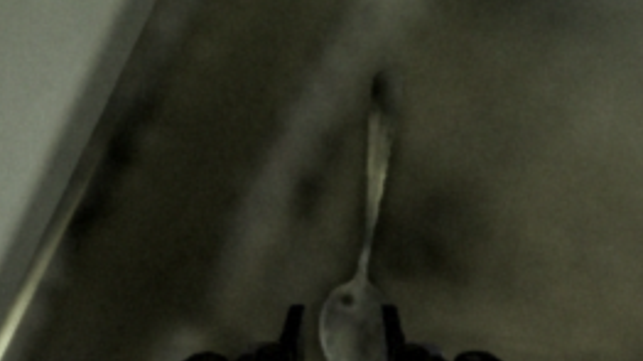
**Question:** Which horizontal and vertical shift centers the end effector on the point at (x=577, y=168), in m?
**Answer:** right: 0.11, up: 0.06

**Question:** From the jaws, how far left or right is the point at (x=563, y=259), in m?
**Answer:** right: 0.11

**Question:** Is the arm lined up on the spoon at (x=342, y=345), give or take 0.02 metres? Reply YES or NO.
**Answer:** NO

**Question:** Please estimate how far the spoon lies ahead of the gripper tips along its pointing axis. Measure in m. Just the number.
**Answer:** 0.06

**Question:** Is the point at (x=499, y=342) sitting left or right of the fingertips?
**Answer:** right

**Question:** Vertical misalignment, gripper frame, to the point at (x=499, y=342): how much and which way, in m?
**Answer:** down: 0.03

